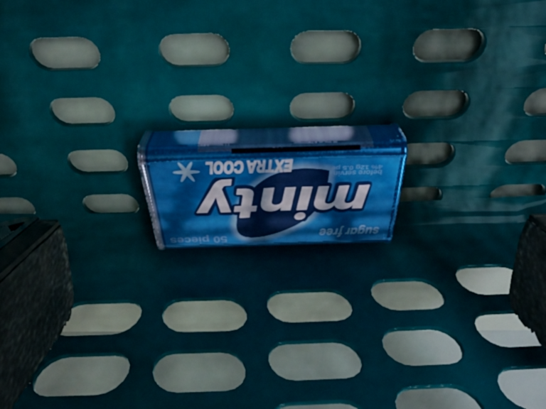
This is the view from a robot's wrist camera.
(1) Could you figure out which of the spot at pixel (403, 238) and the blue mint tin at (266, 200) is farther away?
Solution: spot at pixel (403, 238)
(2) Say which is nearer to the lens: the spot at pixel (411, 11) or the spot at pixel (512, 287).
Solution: spot at pixel (512, 287)
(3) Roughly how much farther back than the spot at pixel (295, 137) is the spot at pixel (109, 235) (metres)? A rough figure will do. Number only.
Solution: 0.03
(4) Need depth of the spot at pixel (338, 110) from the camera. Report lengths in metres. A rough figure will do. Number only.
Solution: 0.14
